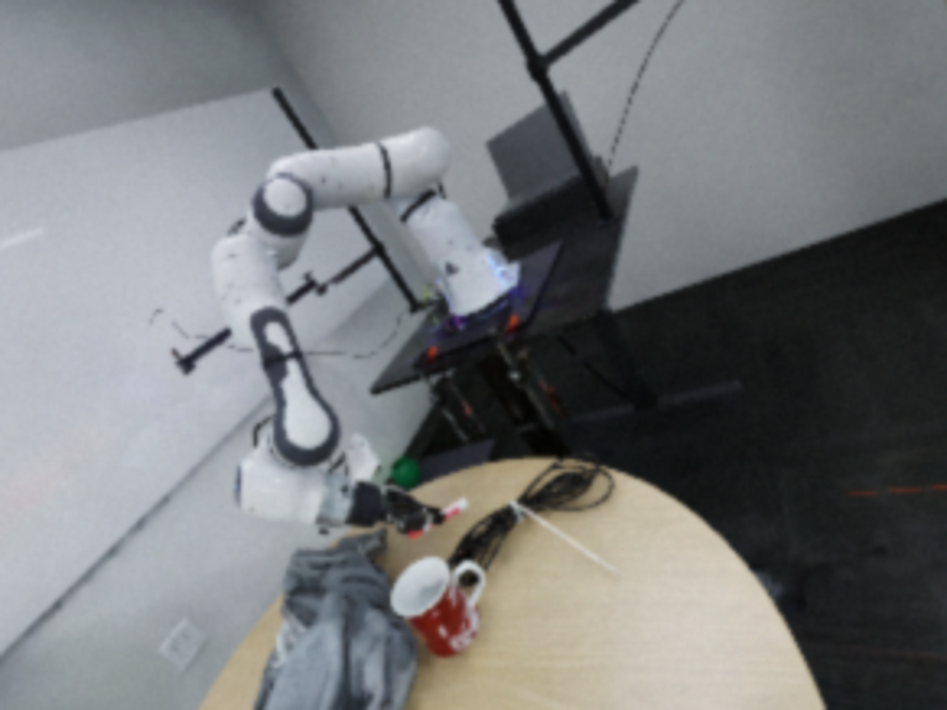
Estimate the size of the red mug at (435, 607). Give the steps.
Actual size ~ 12.3 cm
Edge pixels: (390, 603), (478, 611)
Size in the image = sqrt((478 - 390)**2 + (611 - 603)**2) = 88 px
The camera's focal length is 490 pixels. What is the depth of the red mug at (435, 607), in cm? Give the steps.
Distance from the camera = focal length * actual size / size in the image = 490 * 12.3 / 88 = 68.5 cm
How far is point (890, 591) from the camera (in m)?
1.079
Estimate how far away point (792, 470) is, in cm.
144.3
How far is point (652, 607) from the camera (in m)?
0.569
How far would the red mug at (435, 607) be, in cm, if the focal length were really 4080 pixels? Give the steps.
Distance from the camera = focal length * actual size / size in the image = 4080 * 12.3 / 88 = 570.3 cm
